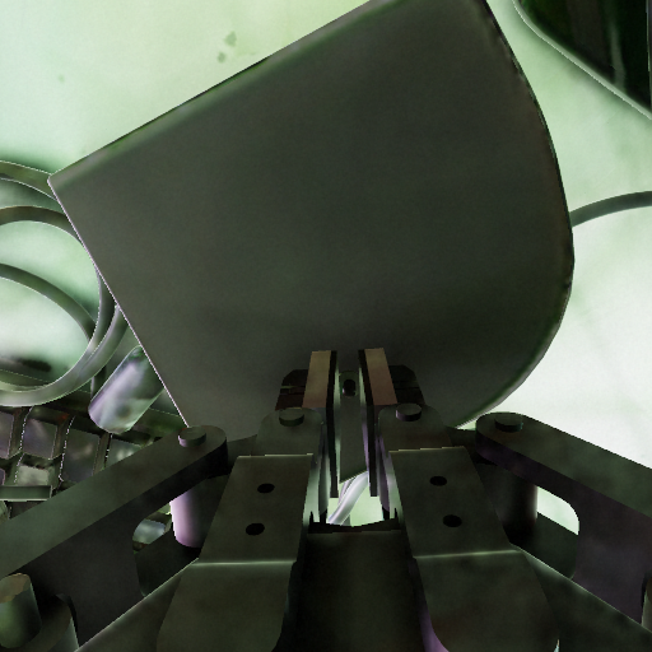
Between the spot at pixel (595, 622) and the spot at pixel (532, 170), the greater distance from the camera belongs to the spot at pixel (532, 170).
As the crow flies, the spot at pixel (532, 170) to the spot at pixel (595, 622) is 11.7 centimeters.
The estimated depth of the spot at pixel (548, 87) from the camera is 22.9 centimeters.
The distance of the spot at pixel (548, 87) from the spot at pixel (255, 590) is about 23.2 centimeters.
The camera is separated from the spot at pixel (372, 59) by 14.3 centimeters.
